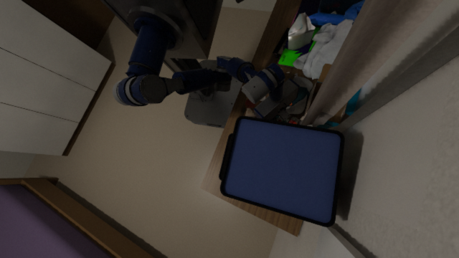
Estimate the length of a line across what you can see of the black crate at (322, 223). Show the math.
Real size: about 18.0 cm
Edges: (276, 211), (290, 123)
Size in the image = sqrt((290 - 276)^2 + (211 - 123)^2) = 89 px
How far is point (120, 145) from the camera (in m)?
1.847
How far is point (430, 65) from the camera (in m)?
0.221
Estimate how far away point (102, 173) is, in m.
1.819
